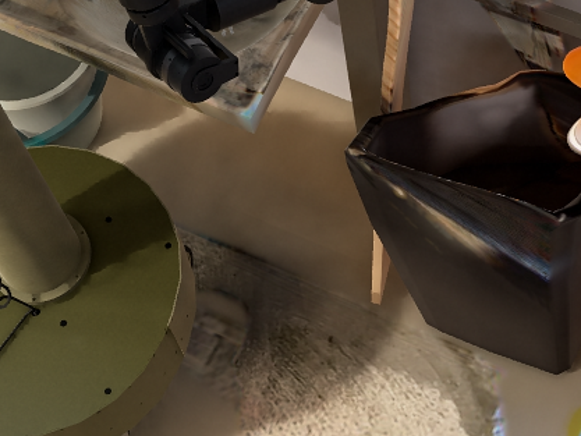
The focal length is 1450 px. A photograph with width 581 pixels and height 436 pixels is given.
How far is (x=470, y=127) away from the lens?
244.7cm

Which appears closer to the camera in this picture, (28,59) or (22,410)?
(22,410)

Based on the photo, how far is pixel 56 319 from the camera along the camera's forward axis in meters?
2.685

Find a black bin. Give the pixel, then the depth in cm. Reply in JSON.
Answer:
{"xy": [537, 277], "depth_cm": 242.6}

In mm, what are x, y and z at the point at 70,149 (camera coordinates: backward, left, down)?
(-2838, 426, -132)

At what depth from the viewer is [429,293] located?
2.751 m

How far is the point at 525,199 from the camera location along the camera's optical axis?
8.301 ft

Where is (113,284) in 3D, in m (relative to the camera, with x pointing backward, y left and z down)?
(-2.702, 0.327, 0.124)

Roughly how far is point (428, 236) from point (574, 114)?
0.320 meters

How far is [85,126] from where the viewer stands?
123.48 inches

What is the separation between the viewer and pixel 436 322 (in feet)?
9.546

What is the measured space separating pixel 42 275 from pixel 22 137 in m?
0.700

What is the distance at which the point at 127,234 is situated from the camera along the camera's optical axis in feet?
9.003

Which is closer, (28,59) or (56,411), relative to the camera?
(56,411)

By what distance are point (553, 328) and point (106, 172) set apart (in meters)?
0.898

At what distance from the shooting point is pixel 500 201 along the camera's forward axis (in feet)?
7.295

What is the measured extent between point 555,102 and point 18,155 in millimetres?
882

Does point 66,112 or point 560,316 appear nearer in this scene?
point 560,316
